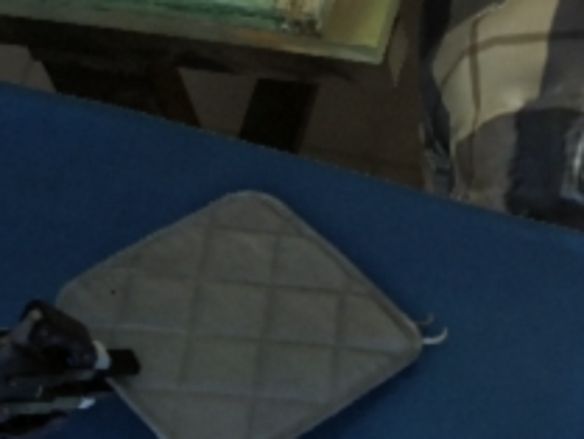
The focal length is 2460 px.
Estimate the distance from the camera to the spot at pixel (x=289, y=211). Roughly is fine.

Approximately 6 feet.

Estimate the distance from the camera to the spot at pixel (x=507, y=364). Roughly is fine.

Approximately 6 feet.

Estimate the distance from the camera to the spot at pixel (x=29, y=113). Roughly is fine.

Approximately 7 feet.

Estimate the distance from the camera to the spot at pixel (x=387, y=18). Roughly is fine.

Approximately 7 feet.

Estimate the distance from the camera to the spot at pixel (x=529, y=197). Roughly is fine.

Approximately 7 feet.

